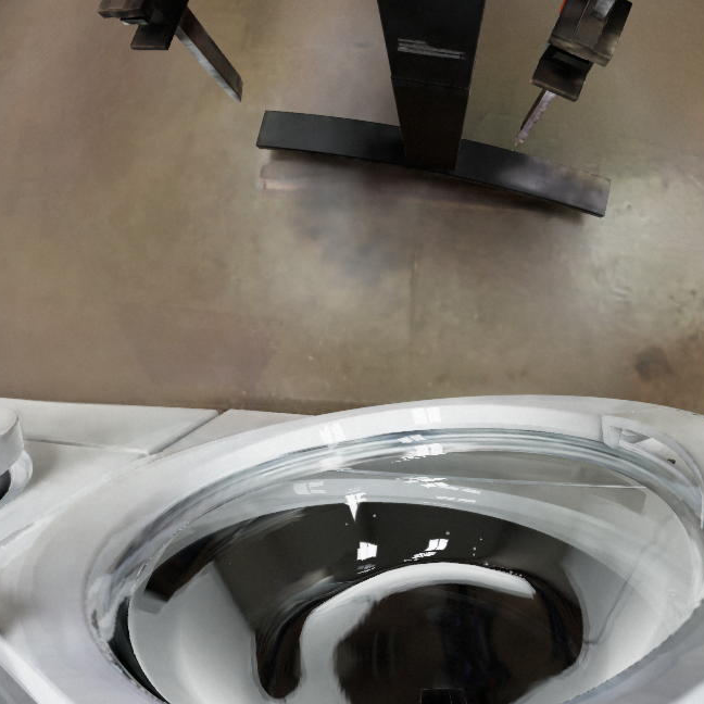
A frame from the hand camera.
the spot at (418,142) observed depth (centimetres) = 65.1
distance from the spot at (34,326) to the spot at (429,102) (centimetres) = 99.8
the spot at (34,326) distance to camera (centimetres) = 99.5
measured distance the spot at (438,164) to the spot at (516,420) (centimetres) = 47.0
